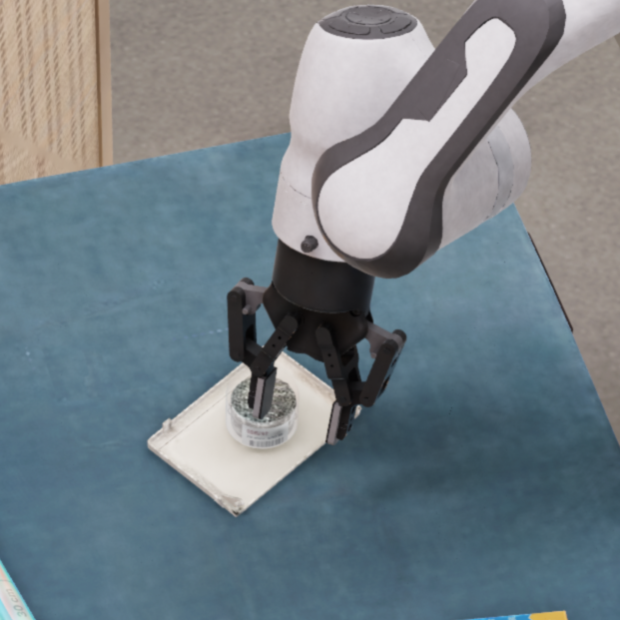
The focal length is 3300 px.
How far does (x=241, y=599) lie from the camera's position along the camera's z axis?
2.488 metres

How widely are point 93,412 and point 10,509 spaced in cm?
11.4

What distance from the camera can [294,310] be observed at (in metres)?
2.436

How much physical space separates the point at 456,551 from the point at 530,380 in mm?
184

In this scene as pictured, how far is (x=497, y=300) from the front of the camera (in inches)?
106.11

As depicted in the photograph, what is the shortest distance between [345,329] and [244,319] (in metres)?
0.083

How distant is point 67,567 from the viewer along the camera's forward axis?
250.2 centimetres

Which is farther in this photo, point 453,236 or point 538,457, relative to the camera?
point 538,457

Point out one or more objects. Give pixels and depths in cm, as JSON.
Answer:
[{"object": "clear container", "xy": [247, 432], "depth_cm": 256.2}]

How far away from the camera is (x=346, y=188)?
221.9 cm

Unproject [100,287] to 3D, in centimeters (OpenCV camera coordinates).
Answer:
(-17.0, -1.9, 269.0)

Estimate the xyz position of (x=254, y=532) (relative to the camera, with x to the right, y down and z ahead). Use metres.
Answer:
(-0.043, 0.171, 2.530)

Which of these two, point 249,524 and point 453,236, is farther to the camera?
point 249,524

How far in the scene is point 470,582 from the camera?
8.218 ft

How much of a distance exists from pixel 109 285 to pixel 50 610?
329 mm

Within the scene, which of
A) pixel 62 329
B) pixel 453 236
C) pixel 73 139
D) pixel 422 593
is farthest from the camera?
pixel 73 139

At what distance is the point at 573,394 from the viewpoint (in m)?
2.631

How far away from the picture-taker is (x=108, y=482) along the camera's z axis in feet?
8.390
